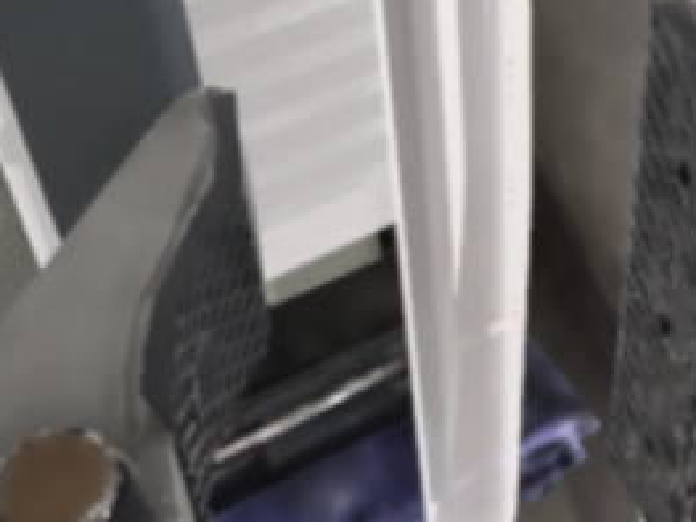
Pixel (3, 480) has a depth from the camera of 8.5 cm.
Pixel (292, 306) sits 29.3 cm from the camera.
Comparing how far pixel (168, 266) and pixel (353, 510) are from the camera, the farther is pixel (353, 510).
